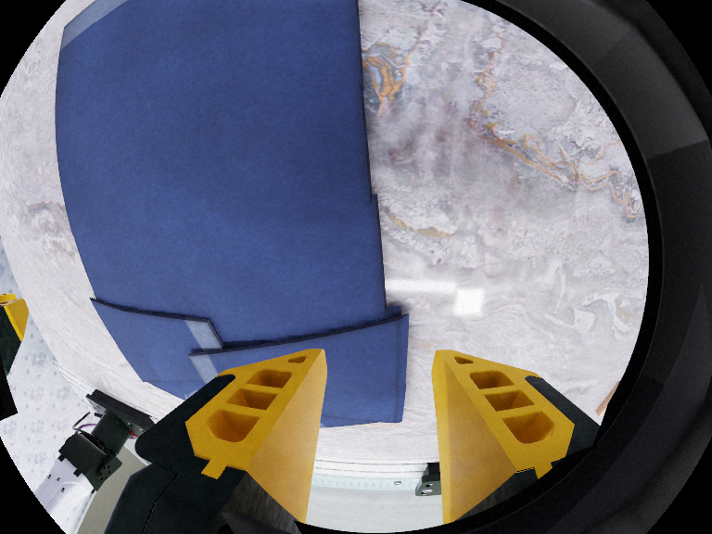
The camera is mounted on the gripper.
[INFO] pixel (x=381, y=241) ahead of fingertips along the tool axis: 6 cm
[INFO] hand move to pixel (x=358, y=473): 1 cm left / 31 cm down / 7 cm forward
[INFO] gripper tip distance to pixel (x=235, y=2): 19 cm
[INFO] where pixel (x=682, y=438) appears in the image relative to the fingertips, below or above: below
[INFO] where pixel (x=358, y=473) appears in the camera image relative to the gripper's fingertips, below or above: below
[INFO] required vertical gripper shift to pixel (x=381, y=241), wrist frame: 2 cm up
